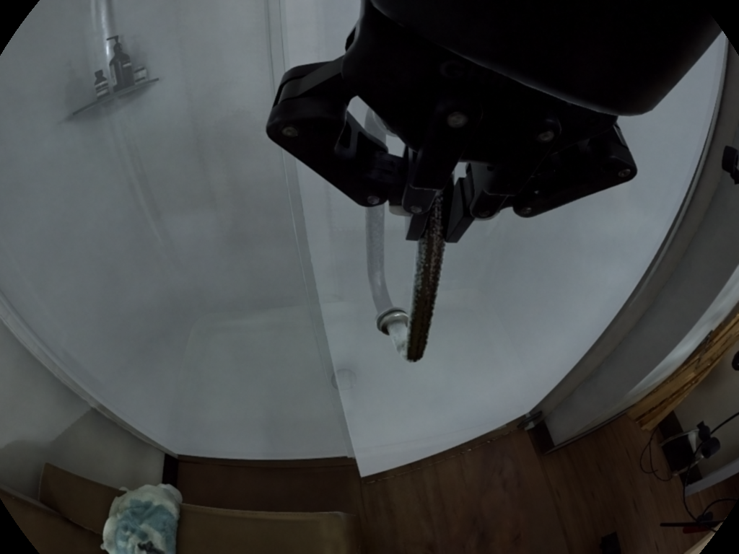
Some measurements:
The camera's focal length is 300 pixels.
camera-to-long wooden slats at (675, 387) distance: 29.2 inches
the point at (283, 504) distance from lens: 33.2 inches
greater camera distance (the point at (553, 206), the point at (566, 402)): the point at (566, 402)
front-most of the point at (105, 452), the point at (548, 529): the point at (105, 452)
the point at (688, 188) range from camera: 13.8 inches
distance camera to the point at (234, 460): 36.9 inches
